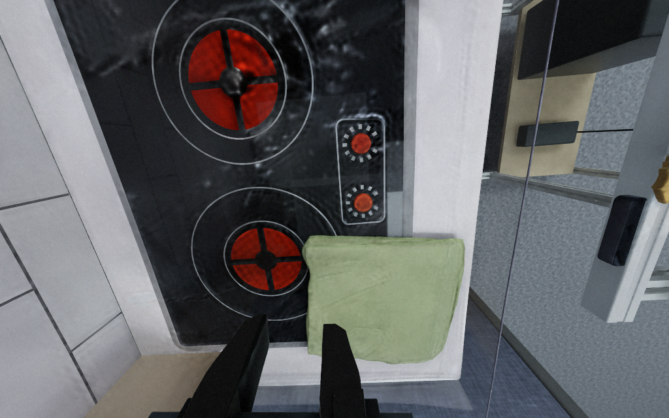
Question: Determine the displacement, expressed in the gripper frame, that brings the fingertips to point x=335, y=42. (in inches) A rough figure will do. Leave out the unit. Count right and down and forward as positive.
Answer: [1, -6, 2]

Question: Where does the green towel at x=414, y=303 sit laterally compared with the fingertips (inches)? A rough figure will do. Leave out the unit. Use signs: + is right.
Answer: 3

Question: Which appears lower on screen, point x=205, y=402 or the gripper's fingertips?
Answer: point x=205, y=402

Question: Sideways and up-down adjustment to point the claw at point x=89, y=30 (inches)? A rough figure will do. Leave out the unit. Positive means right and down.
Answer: [-4, -6]

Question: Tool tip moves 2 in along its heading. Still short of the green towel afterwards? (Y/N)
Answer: N

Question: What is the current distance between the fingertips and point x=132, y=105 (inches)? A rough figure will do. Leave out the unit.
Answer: 7

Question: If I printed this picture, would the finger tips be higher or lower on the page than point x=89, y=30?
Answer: lower

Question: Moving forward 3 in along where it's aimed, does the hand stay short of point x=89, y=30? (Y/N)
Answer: N

